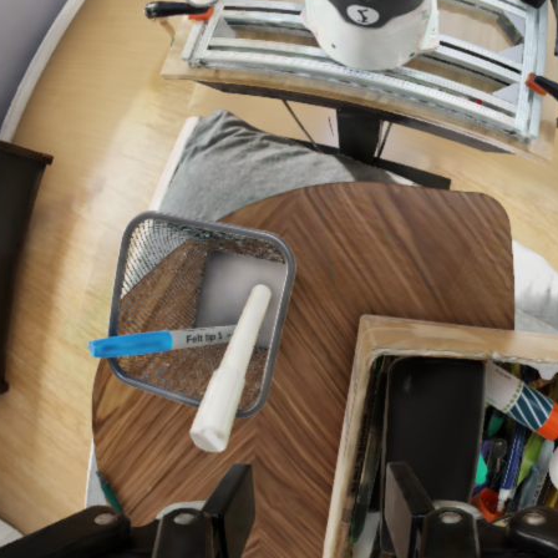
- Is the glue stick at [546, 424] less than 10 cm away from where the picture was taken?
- No.
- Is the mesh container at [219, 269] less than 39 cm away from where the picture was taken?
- Yes.
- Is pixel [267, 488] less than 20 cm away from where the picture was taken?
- No.
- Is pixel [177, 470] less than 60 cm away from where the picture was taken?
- Yes.
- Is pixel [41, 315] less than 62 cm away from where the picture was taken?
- No.
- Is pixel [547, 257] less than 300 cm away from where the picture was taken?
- Yes.
